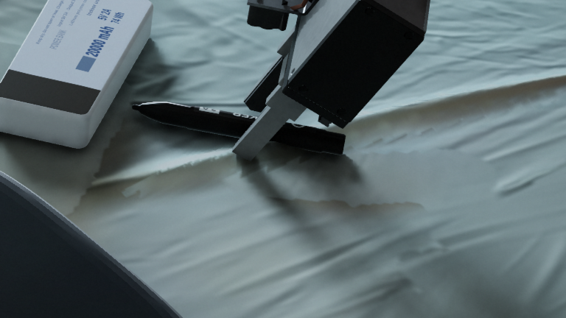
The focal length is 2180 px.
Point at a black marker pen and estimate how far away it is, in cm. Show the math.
Position in the image: (207, 122)
Edges: (191, 129), (195, 106)
Span in the image = √((195 - 191)² + (129 - 106)²) = 23 px
Actual span ≈ 1.5 cm
Depth = focal length · actual span / span in the image = 2180 · 1.5 / 23 = 142.2 cm
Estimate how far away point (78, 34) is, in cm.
139.1
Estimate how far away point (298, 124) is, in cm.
136.8
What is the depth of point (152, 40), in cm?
144.4
